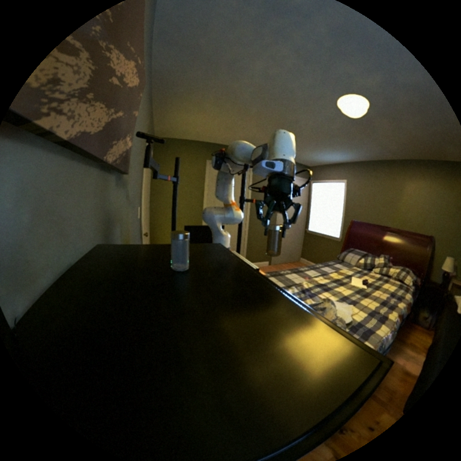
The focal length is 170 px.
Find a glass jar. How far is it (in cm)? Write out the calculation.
Position in the image: (182, 258)
Edge pixels: (171, 254), (189, 255)
Size in pixels = √((189 - 171)² + (255 - 254)²) = 18 px
True size ≈ 4.2 cm
Depth = focal length · true size / size in pixels = 170 · 4.2 / 18 = 39.7 cm
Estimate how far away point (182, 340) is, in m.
0.180
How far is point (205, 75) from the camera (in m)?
1.041
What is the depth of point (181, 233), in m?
0.372
